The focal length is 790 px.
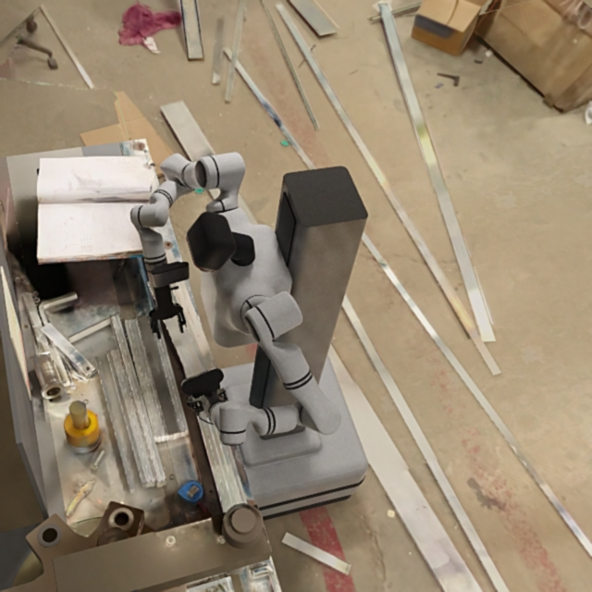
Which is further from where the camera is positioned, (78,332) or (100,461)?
(78,332)

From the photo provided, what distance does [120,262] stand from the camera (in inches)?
93.46

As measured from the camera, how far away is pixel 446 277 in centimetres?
353.9

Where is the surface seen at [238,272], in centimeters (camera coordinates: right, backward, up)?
(-13.5, -185.5, 5.5)

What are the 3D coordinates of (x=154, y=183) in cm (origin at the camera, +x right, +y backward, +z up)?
(-46.4, -258.8, 36.7)

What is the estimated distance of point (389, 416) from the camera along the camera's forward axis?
309.2cm

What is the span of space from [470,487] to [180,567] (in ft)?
5.226

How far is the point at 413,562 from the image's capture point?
9.067 ft

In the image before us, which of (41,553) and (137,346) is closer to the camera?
(41,553)

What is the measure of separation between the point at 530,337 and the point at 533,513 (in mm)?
799

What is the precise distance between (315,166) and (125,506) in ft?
7.698

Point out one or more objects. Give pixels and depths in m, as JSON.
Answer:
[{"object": "open paper notebook", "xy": [103, 201], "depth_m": 2.311}, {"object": "short metal bar", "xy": [67, 350], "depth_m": 2.165}, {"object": "long silver strip", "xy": [474, 302], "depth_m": 3.466}, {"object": "long thin strip", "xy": [398, 400], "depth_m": 3.133}]

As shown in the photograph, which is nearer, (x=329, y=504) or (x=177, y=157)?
(x=177, y=157)

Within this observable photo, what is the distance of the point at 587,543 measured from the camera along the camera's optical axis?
287.7cm

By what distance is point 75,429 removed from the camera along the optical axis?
1959 mm

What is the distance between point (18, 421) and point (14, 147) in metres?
2.406

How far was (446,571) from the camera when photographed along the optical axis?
2750 mm

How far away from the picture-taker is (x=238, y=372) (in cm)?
277.7
